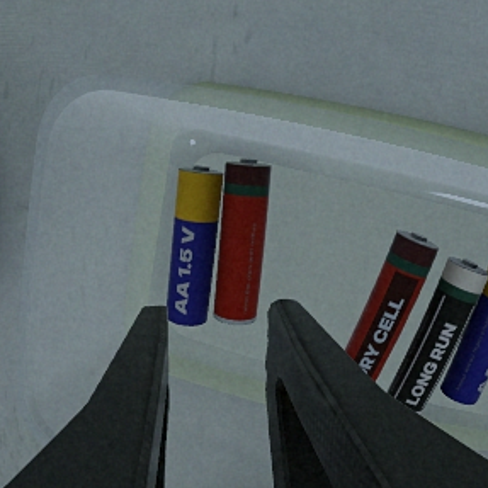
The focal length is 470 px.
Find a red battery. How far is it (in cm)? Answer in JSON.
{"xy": [244, 264], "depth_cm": 13.6}
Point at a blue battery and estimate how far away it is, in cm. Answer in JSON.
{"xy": [192, 283], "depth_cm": 14.2}
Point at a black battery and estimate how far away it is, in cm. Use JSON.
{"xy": [458, 289], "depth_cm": 11.4}
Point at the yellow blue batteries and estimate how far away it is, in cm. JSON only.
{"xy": [471, 356], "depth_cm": 11.4}
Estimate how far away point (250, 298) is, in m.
0.139
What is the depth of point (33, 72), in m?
0.176
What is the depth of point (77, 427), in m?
0.049
